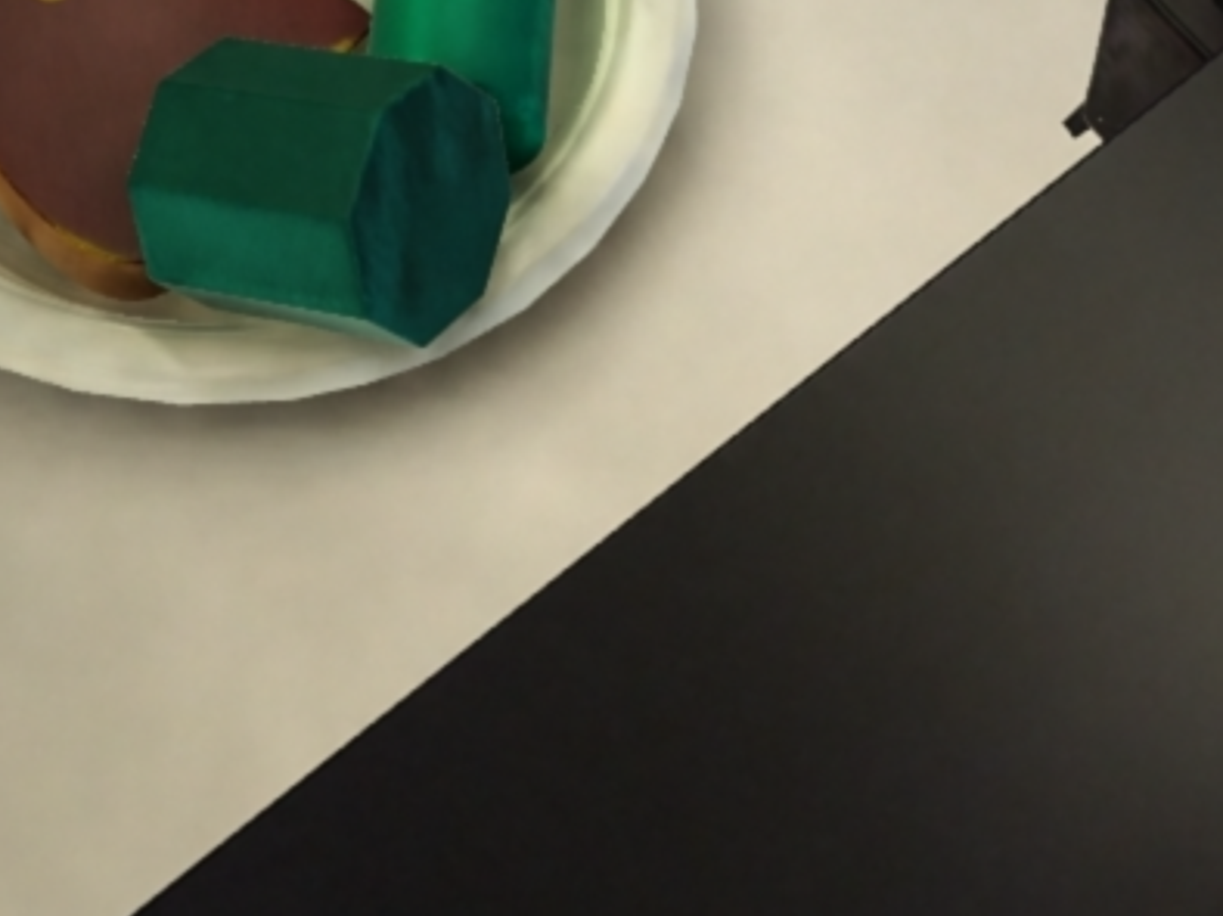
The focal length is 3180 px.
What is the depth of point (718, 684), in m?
0.292
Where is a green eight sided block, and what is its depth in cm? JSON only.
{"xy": [374, 163], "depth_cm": 43.6}
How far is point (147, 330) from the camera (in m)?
0.459
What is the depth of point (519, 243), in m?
0.471
